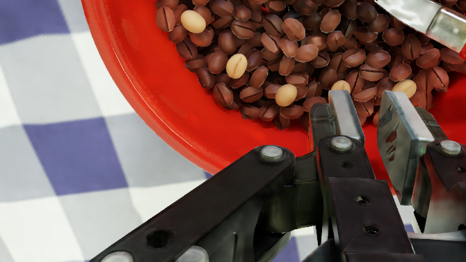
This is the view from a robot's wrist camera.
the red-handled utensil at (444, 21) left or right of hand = right
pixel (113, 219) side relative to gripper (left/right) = left
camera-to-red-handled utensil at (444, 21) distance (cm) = 16.4
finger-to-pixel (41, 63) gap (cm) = 15.0
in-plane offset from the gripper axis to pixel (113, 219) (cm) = left 11.7 and down 9.4
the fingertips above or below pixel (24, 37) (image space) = below
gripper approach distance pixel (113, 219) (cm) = 5.6
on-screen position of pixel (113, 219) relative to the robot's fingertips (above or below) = below
